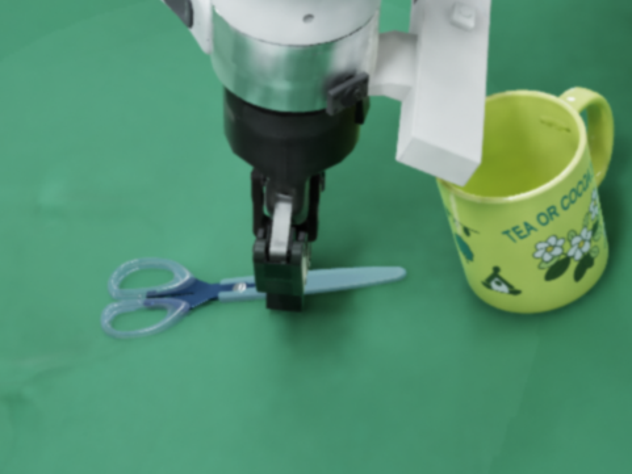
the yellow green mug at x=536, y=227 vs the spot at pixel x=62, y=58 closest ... the yellow green mug at x=536, y=227
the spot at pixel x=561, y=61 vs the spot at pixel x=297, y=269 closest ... the spot at pixel x=297, y=269
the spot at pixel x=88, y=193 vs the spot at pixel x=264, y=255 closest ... the spot at pixel x=264, y=255
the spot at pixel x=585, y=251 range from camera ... 1093 millimetres
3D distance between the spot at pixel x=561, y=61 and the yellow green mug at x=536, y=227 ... 220 millimetres
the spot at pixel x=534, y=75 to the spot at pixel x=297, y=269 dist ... 264 millimetres
